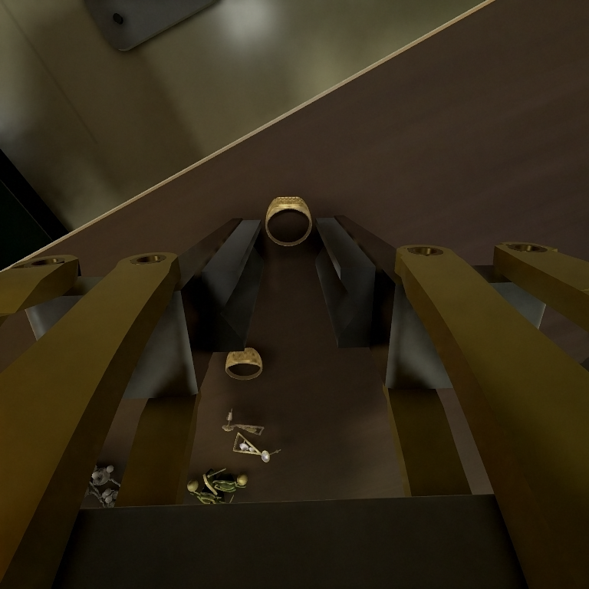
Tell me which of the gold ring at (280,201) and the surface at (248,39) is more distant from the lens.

The surface at (248,39)

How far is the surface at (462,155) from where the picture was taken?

Approximately 12.6 centimeters

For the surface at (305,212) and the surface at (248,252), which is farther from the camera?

The surface at (305,212)

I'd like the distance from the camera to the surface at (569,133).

Approximately 12.5 centimeters

